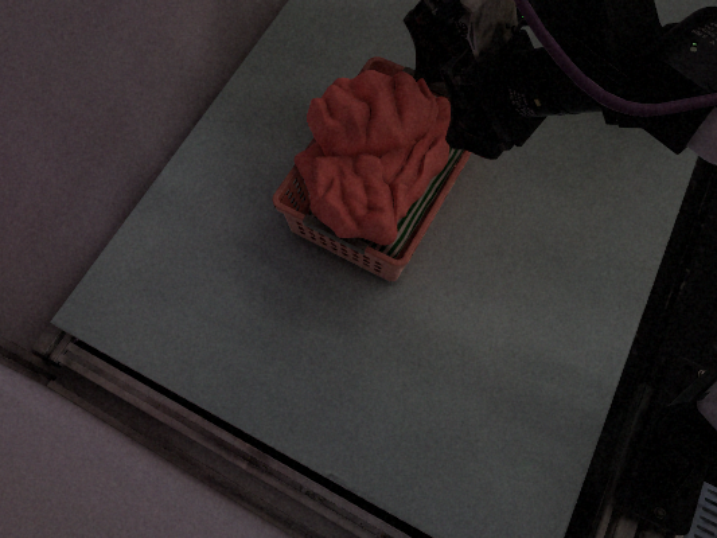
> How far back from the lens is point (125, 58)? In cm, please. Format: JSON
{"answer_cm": 76.1}
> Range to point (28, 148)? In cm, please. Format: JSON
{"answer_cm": 67.7}
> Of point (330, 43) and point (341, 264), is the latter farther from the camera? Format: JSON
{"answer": false}
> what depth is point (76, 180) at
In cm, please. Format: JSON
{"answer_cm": 77.2}
